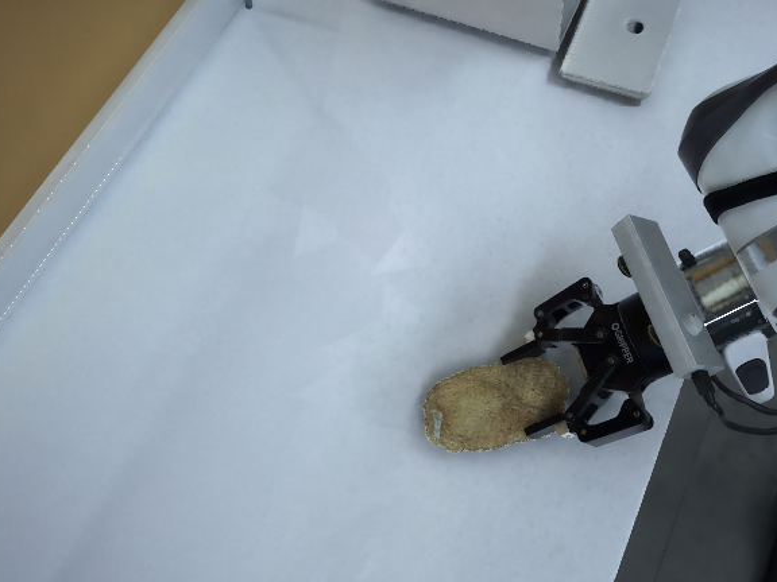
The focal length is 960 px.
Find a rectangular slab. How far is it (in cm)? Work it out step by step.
Pixel: (631, 61)
Opposite edges: (576, 24), (663, 53)
Size in pixels = √((663 - 576)² + (53 - 24)²) = 92 px
Physical size ≈ 10.1 cm
Distance from the camera = focal length × physical size / size in pixels = 960 × 10.1 / 92 = 105.4 cm
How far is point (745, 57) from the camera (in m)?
1.061
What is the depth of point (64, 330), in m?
0.891
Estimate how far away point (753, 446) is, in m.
1.741
